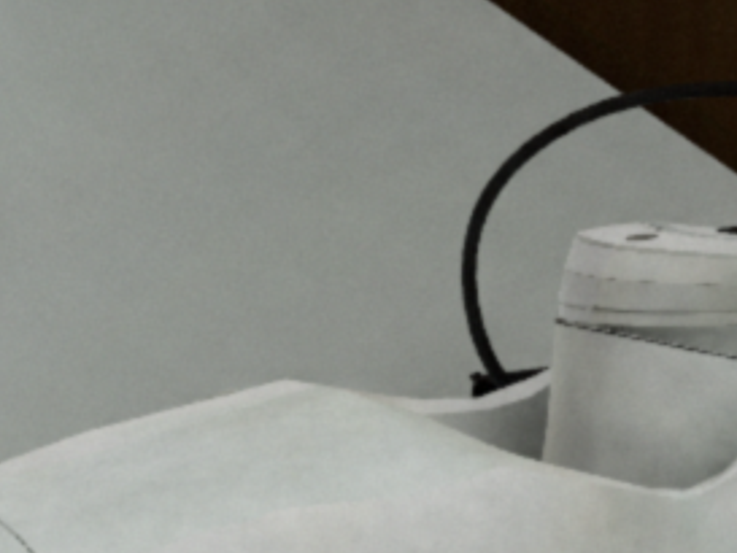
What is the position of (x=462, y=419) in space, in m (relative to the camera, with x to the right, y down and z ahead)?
(0.018, 0.027, 1.253)

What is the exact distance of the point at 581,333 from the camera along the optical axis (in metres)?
1.211

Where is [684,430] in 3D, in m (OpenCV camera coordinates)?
(0.056, 0.027, 1.194)

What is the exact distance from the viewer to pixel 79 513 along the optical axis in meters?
1.154

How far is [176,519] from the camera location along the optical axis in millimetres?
1147

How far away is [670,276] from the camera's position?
1.197 m

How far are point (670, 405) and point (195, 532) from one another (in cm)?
10.0

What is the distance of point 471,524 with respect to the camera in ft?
3.796

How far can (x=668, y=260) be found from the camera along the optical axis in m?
1.198

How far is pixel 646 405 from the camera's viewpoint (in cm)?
119.8

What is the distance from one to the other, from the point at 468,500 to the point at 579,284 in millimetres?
70

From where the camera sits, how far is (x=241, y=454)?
1.167 metres

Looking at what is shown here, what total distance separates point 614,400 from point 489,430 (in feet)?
0.190

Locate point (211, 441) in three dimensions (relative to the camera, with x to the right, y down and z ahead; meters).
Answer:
(-0.027, 0.029, 1.175)

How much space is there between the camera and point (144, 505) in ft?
3.779
